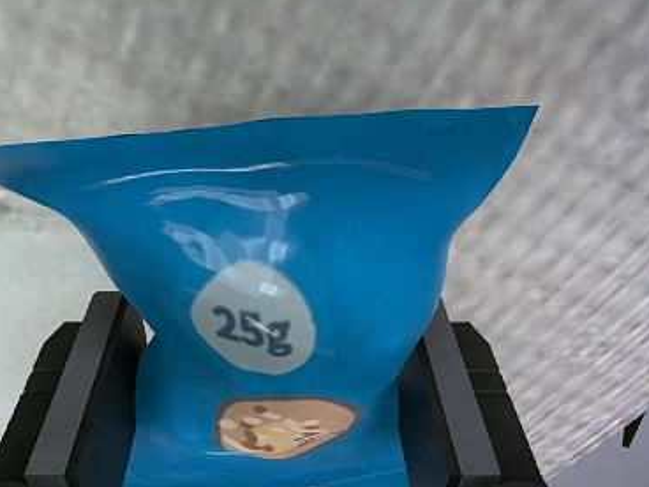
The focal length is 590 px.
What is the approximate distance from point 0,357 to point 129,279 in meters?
0.10

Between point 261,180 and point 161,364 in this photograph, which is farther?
point 161,364

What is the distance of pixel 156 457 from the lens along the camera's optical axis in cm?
10.8

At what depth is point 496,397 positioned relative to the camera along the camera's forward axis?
9.1 cm

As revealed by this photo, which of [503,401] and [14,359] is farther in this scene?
[14,359]

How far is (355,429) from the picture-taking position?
10.0cm

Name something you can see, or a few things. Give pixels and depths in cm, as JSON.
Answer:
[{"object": "blue snack packet", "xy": [268, 341], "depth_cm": 7.7}]

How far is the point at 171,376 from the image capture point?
9.2 centimetres

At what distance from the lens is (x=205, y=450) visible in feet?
0.33

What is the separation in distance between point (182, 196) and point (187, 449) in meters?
0.05

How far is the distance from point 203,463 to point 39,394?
36 millimetres

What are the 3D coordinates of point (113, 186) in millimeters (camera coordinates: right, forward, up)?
(-27, 72, 7)

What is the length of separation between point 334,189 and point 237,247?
0.047ft

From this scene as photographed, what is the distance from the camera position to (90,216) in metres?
0.07

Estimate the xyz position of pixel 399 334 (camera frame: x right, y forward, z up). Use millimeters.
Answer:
(10, 83, -13)

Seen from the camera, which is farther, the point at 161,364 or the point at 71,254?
the point at 71,254

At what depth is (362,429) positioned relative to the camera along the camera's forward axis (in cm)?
10.2

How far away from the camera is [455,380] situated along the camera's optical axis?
88mm
